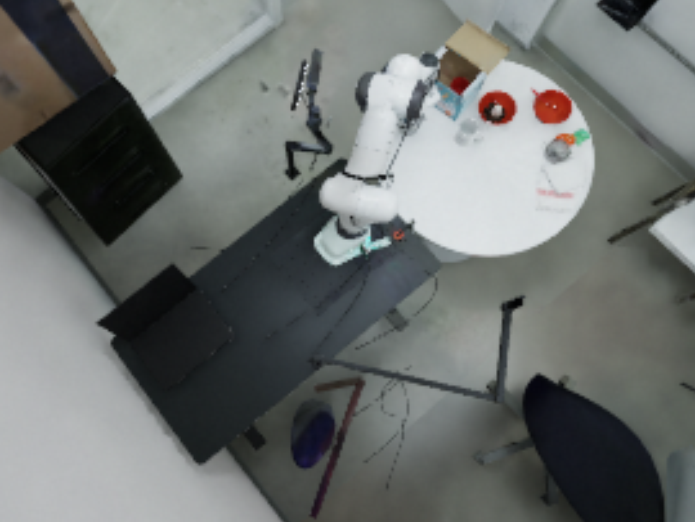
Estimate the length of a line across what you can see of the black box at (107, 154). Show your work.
Real span ~ 53.2 cm
Opposite edges: (58, 197), (147, 121)
Apparent span = sqrt((147 - 58)**2 + (197 - 121)**2) = 117 px
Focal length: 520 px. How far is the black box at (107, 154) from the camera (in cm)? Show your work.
Distance from the camera = focal length * real span / apparent span = 520 * 53.2 / 117 = 236.4 cm
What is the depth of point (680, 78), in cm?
251.6
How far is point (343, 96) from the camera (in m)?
3.123
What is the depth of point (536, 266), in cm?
284.6
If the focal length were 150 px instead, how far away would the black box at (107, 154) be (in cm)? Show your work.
Distance from the camera = focal length * real span / apparent span = 150 * 53.2 / 117 = 68.2 cm
